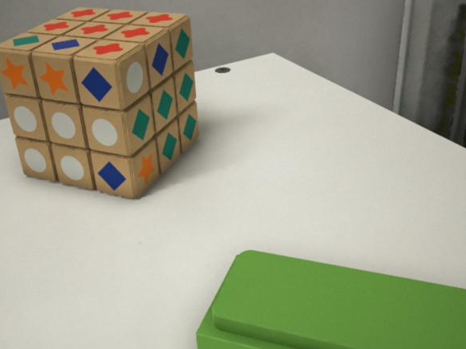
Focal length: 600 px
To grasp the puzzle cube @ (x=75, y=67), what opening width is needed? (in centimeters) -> My estimate is 7.7 centimetres.
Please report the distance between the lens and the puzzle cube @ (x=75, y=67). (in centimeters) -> About 20.9 centimetres.
